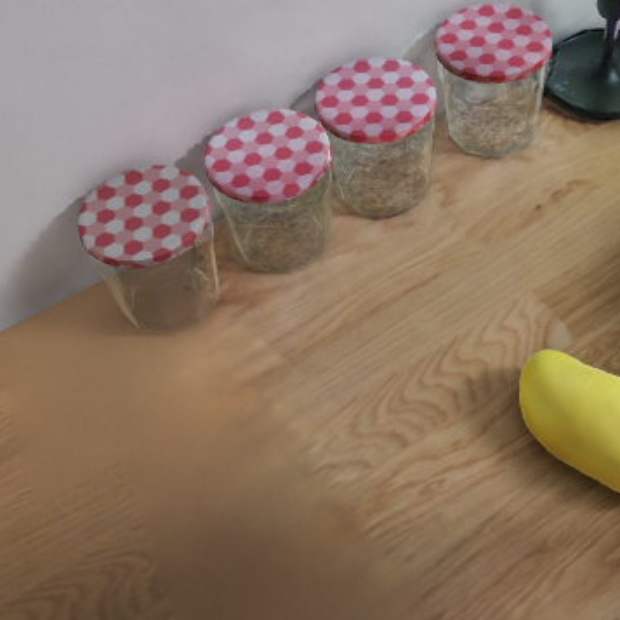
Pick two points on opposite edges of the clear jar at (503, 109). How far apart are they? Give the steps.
Physical size ≈ 7.3 cm
Edges: (446, 109), (539, 110)
Size in the image = √((539 − 446)² + (110 − 109)²) = 93 px
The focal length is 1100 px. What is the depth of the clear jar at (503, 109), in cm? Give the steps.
Distance from the camera = focal length × physical size ÷ size in the image = 1100 × 7.3 ÷ 93 = 86.3 cm
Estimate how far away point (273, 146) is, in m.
0.776
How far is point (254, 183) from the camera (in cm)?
75.3
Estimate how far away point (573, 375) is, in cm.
68.6
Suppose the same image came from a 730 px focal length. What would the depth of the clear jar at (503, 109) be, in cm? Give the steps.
Distance from the camera = focal length × physical size ÷ size in the image = 730 × 7.3 ÷ 93 = 57.3 cm
